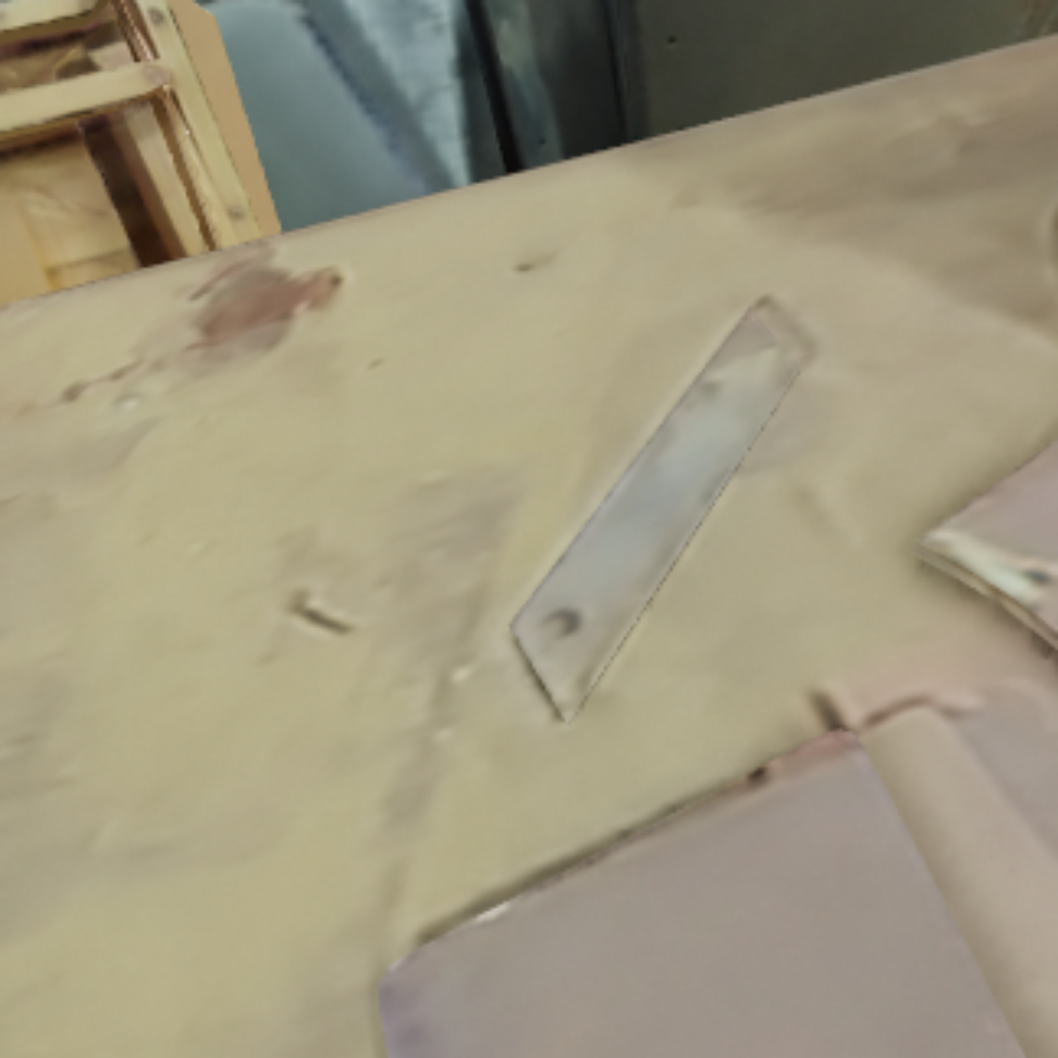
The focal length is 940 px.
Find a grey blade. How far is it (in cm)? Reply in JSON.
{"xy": [579, 602], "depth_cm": 17.9}
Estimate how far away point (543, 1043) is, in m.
0.13
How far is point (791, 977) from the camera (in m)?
0.13
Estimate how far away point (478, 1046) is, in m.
0.13
